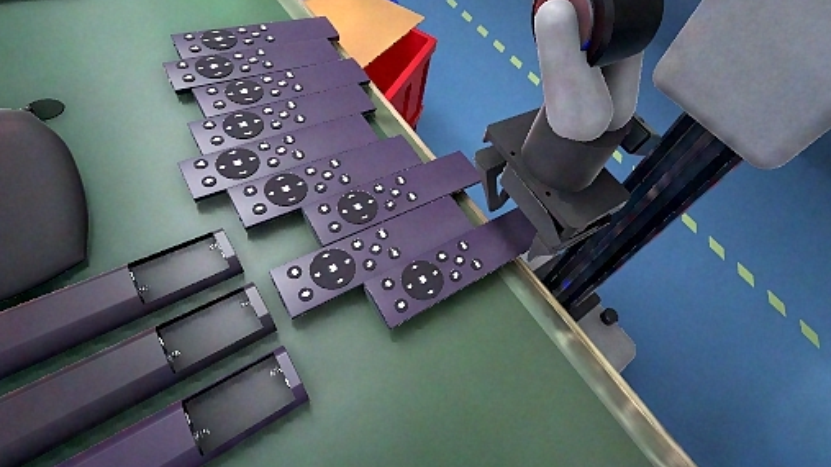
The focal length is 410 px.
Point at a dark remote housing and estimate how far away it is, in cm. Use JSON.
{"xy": [164, 285], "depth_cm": 29.6}
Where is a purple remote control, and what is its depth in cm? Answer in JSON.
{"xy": [418, 277], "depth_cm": 33.3}
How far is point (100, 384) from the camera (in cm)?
24.5
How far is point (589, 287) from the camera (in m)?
0.865
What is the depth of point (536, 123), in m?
0.277
